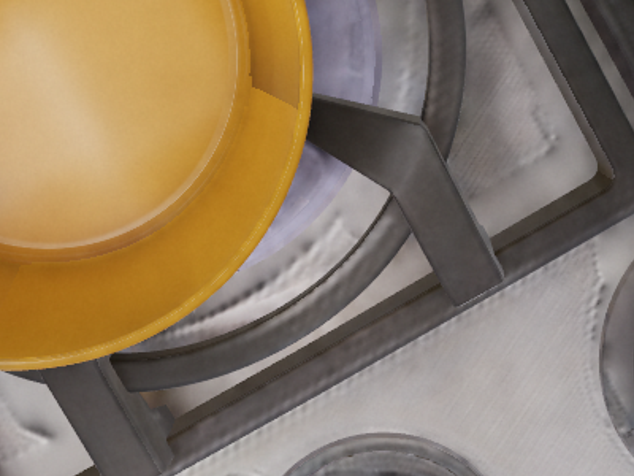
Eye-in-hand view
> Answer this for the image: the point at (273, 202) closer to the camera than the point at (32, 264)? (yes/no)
Yes.
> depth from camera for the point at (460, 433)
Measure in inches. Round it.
~10 inches.
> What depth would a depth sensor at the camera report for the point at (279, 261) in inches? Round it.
~9 inches.
